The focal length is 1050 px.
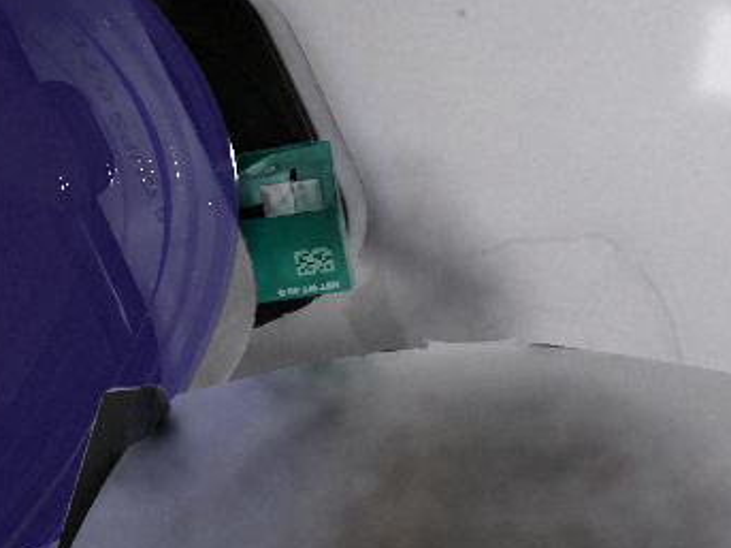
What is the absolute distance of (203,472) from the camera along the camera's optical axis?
91 mm

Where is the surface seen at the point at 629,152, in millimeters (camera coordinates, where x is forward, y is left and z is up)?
(427, -109, 50)

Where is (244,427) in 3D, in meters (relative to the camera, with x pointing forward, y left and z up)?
(0.099, 0.011, -0.014)

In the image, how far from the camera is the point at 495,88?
43.2 cm

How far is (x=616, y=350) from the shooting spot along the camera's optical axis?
0.444 m

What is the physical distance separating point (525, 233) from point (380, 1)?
0.114 meters

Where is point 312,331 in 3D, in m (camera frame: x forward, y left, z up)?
(0.469, 0.023, -0.025)

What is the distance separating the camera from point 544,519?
0.075 metres

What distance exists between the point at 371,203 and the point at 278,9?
0.292 feet

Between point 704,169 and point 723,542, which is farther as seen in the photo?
point 704,169

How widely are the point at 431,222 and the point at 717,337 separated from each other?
0.427 feet

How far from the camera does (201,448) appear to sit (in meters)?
0.097

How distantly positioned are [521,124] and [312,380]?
0.337m

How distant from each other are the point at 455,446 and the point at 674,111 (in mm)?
363

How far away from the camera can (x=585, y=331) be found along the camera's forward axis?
1.460ft

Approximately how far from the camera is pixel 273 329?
0.472m

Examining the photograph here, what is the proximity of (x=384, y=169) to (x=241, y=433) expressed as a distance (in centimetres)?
35.6

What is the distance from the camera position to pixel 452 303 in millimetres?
454

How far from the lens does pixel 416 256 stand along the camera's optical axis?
1.486 ft
